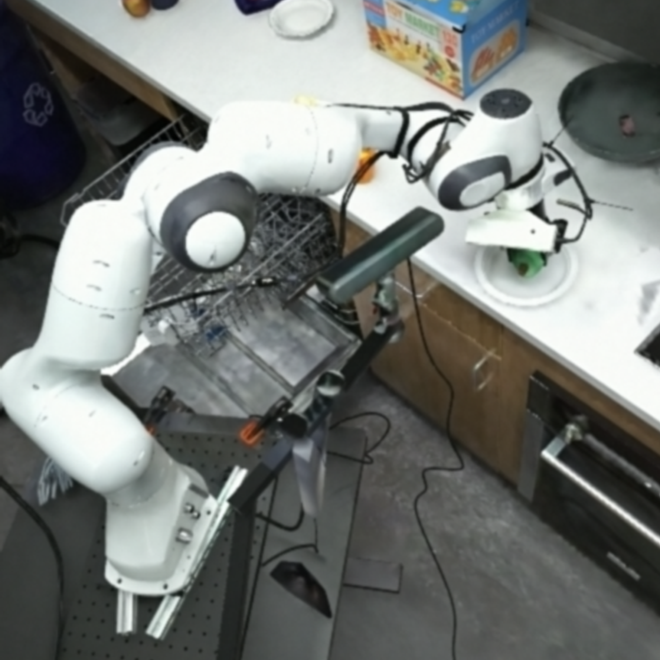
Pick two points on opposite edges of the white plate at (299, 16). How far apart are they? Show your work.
Real size ≈ 15.3 cm
Edge pixels: (269, 14), (332, 14)
Size in the image = 332 - 269 = 63 px
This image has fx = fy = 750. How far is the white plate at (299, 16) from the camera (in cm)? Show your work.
Depth = focal length × real size / size in the image = 750 × 15.3 / 63 = 182.1 cm
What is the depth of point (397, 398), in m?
2.223
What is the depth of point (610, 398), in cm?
125.6
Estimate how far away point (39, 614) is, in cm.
127.5
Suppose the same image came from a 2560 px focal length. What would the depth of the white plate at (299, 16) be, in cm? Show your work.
Depth = focal length × real size / size in the image = 2560 × 15.3 / 63 = 621.7 cm
